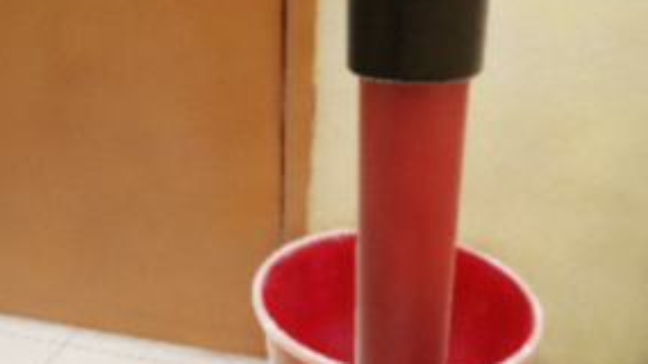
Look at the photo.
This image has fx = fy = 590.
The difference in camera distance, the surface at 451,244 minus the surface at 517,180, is -62 cm.
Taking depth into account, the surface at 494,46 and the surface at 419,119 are 62 cm apart.
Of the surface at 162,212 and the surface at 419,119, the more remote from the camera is the surface at 162,212.
